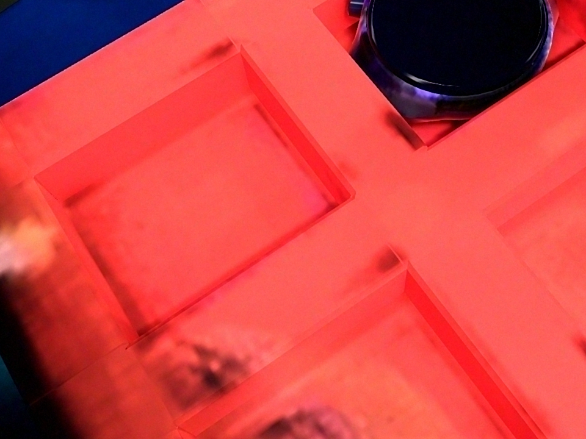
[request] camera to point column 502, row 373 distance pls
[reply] ~15.0 cm
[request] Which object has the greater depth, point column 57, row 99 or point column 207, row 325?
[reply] point column 57, row 99
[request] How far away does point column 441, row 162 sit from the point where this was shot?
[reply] ~16.9 cm
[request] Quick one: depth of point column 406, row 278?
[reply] ~16.6 cm
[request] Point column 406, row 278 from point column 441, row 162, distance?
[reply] ~2.8 cm
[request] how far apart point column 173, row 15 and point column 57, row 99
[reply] ~3.6 cm
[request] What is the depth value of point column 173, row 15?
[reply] ~19.3 cm
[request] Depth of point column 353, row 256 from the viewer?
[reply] ~16.3 cm
